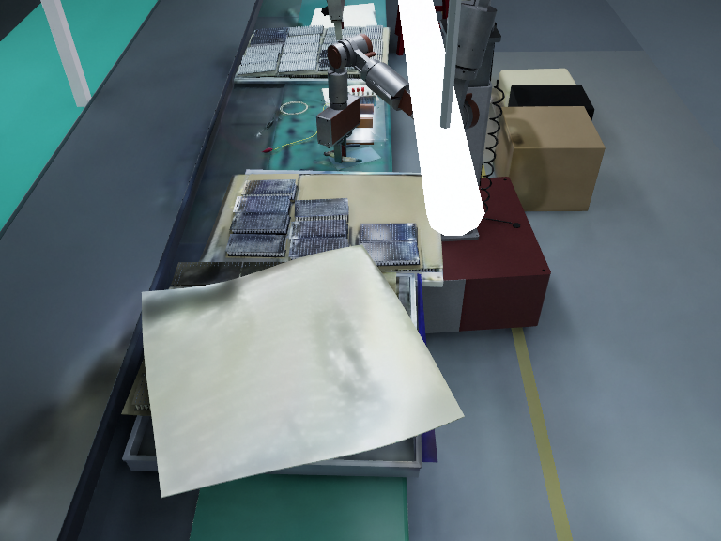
1. Guess how far the rectangular module @ (332,207) is from the lens. Measure in m.
1.60 meters
2. how about the spot at pixel (68,144), is it farther than 1.2 meters from the camera
yep
3. the spot at pixel (96,403) or the spot at pixel (399,531) nearer to camera
the spot at pixel (399,531)
4. i need the depth for the spot at pixel (467,479)
Measure in m.
1.92 meters
